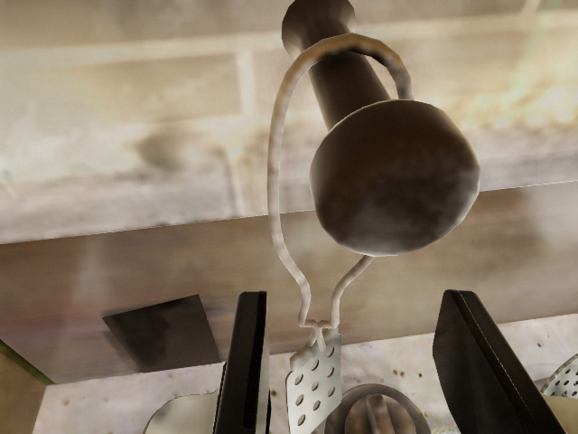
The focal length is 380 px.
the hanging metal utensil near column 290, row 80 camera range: 5.5 cm
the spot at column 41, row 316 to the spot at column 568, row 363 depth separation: 3.9 cm
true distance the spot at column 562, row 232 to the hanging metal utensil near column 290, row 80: 17.5 cm
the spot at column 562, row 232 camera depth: 17.4 cm
